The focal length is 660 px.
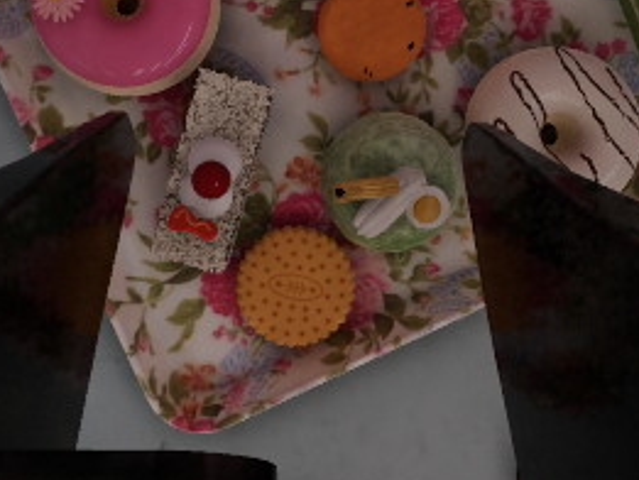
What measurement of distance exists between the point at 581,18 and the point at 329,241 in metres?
0.143

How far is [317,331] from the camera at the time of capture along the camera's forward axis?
0.273 m

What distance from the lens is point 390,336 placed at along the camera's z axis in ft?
0.886

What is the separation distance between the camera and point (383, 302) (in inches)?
11.04

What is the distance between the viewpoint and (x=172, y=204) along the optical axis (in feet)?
0.793

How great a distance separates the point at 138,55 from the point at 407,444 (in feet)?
0.637

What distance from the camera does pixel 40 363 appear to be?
104 mm

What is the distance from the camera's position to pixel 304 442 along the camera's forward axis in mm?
290

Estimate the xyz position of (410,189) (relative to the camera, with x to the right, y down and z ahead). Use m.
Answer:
(0.033, -0.019, 0.236)

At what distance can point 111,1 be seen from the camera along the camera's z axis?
0.245 m

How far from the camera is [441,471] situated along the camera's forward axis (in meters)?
0.295

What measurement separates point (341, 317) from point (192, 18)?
0.431 ft

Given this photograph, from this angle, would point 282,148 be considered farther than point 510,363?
Yes

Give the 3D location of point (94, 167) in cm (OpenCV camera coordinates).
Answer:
(-4.2, -1.4, 12.2)

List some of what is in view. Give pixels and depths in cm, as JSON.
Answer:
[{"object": "orange round cookie", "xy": [282, 300], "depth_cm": 27.1}, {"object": "green sweet", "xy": [383, 177], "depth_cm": 23.3}]

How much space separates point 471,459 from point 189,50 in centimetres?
20.6
